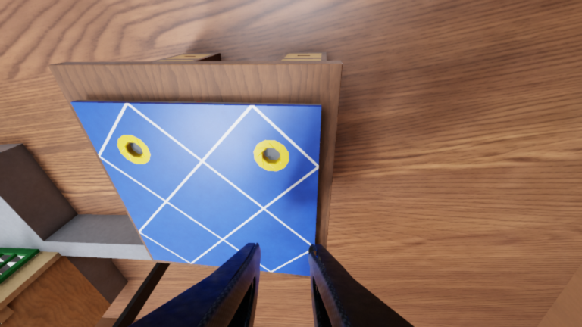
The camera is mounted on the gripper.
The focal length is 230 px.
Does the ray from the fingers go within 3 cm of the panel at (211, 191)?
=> No
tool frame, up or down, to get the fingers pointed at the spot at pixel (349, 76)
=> Up
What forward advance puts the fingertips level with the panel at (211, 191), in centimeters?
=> About 3.5 cm
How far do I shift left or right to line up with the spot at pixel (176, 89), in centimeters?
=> 5.2 cm to the left
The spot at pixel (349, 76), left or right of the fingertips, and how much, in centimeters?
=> 5.6 cm to the right
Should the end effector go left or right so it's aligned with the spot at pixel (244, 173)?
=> Left
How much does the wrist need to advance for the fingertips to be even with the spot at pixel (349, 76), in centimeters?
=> About 13.6 cm
